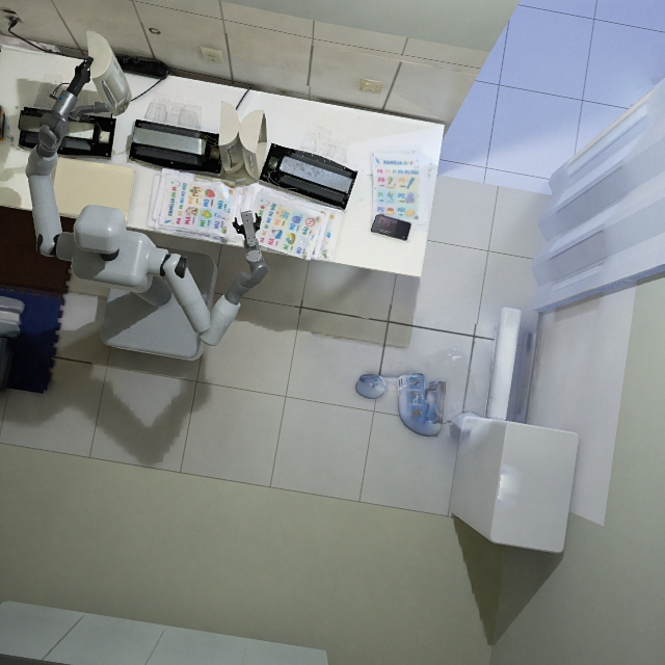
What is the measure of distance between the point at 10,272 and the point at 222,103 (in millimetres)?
1772

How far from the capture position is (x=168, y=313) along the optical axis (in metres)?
3.853

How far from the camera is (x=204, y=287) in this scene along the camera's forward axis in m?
3.872

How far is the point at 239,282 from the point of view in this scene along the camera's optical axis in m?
2.903

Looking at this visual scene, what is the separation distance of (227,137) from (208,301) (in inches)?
44.90

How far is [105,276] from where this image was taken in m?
2.799

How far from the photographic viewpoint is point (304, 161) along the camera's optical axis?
10.693ft

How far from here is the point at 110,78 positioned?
277.4 cm

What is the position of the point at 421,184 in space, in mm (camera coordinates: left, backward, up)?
(-369, -3328, 615)

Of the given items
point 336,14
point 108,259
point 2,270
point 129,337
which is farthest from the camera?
point 2,270

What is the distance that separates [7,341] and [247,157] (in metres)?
1.758

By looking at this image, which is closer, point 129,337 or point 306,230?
point 306,230

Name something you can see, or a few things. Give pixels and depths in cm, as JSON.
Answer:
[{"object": "beige cover", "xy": [102, 64], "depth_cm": 268.9}, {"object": "black smartphone", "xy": [397, 225], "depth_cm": 329.4}]

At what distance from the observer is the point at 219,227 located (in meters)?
3.240

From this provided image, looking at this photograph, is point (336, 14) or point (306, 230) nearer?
point (336, 14)

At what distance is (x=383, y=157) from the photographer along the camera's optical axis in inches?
131.05

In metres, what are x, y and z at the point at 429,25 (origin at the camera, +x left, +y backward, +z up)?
(-0.313, -2.584, 0.991)

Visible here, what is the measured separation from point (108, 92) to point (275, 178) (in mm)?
736
